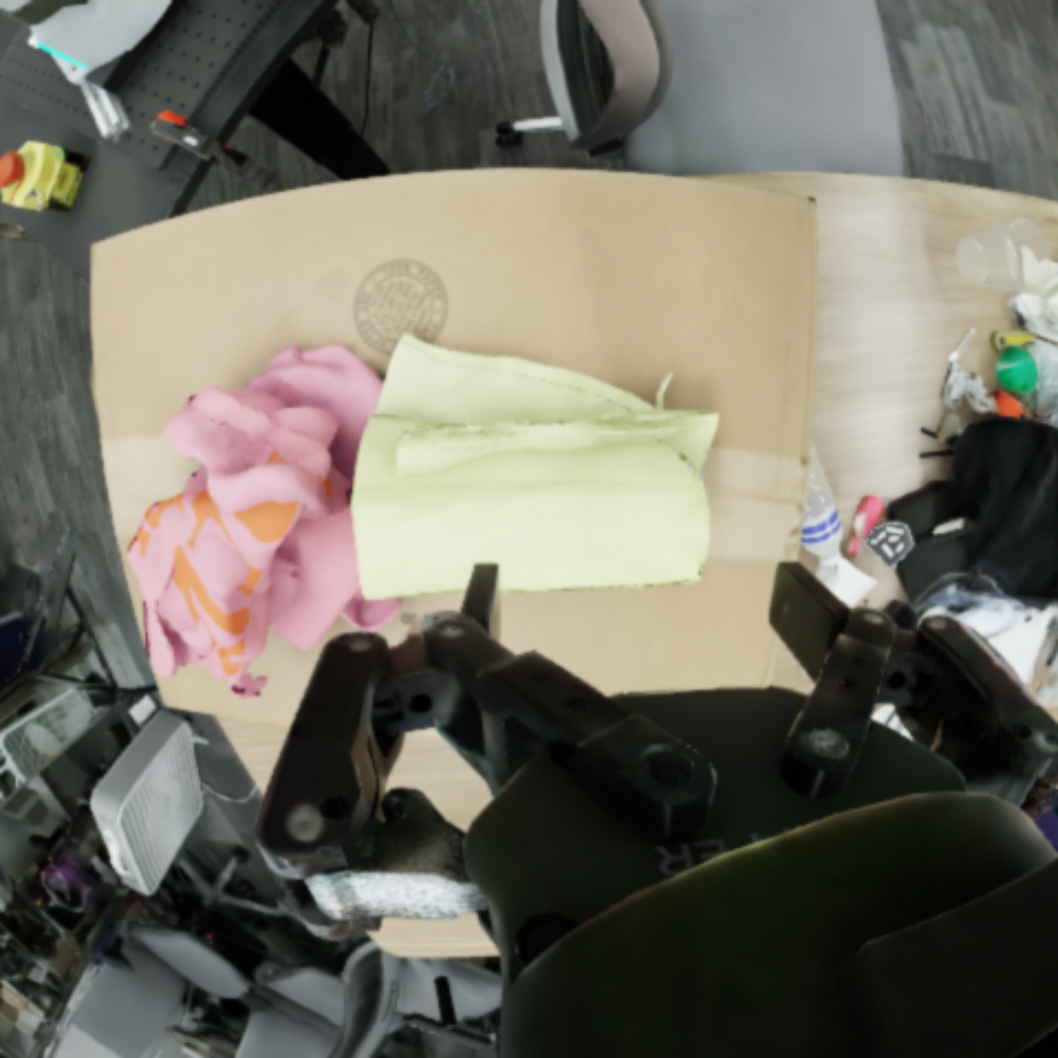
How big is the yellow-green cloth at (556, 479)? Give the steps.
True span: about 15.5 cm
Edge pixels: (357, 465), (704, 490)
Apparent span = sqrt((704 - 357)^2 + (490 - 465)^2) = 348 px
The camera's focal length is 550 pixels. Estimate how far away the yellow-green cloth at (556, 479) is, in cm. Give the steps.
Depth = focal length * true span / apparent span = 550 * 15.5 / 348 = 24.5 cm
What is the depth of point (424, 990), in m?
1.290
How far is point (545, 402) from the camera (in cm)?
27.6
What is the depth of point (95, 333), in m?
0.251
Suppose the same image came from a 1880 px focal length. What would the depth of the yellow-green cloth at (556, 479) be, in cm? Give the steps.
Depth = focal length * true span / apparent span = 1880 * 15.5 / 348 = 83.7 cm
